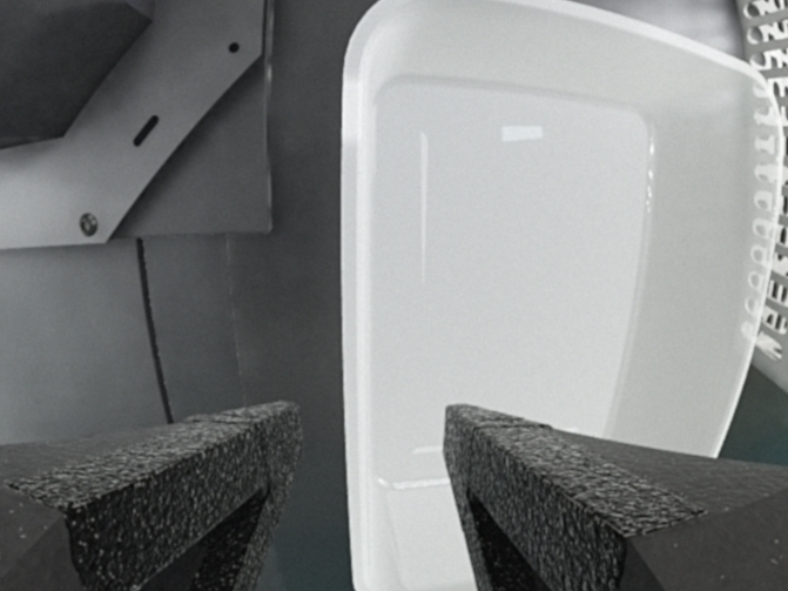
<question>Ignoring left-right and up-down, how far ahead of the fingers along the gripper's pointing direction is the spot at pixel 298,169? In cm, please.</question>
<answer>7.0</answer>
<question>Ignoring left-right and up-down, how far ahead of the fingers along the gripper's pointing direction is the spot at pixel 335,242? In cm, please.</question>
<answer>7.2</answer>
<question>Ignoring left-right and up-down, how far ahead of the fingers along the gripper's pointing direction is the spot at pixel 317,237? In cm, please.</question>
<answer>7.2</answer>
<question>For this frame, decide whether the end effector is aligned with the spot at pixel 335,242 to within 5 centimetres.</question>
<answer>Yes</answer>
<question>Is the gripper more to the left than the spot at pixel 298,169 is?</question>
<answer>No</answer>
<question>Looking at the wrist feed, should the fingers be moved up or down to point at the spot at pixel 317,237?</question>
<answer>up</answer>
